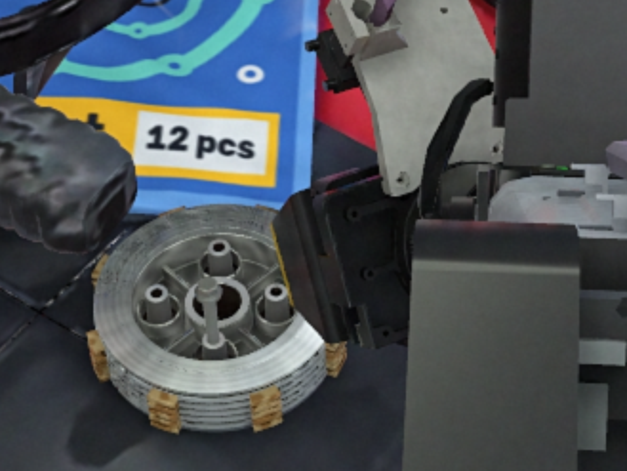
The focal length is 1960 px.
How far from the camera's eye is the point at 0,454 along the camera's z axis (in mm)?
851

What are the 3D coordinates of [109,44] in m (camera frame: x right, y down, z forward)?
(-0.105, -0.098, 1.011)

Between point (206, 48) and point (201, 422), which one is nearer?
point (201, 422)

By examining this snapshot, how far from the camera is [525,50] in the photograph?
62.7 centimetres

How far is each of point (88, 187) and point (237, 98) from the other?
1.482ft

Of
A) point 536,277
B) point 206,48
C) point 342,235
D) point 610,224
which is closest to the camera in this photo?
point 536,277

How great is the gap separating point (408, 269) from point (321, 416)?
0.171m

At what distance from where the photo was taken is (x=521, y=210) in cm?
49.5

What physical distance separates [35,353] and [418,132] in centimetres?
25.8

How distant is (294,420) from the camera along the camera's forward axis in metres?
0.858

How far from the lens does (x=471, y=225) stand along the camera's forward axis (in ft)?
1.147

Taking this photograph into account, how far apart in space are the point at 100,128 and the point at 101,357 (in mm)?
157

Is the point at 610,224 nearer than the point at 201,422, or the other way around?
the point at 610,224

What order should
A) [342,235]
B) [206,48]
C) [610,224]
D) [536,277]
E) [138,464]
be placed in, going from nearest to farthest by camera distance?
[536,277] < [610,224] < [342,235] < [138,464] < [206,48]

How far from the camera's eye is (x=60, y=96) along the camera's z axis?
0.986 metres

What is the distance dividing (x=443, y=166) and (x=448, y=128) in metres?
0.022

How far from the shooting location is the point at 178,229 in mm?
889

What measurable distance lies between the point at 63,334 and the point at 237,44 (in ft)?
0.648

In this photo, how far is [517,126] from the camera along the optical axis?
607 millimetres

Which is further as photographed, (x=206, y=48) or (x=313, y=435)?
(x=206, y=48)

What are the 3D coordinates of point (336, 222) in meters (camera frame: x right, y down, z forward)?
(0.008, -0.005, 0.707)

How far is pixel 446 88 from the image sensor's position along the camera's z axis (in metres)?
0.712

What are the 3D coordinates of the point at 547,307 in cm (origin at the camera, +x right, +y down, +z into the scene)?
(4.0, 1.2, 33.6)
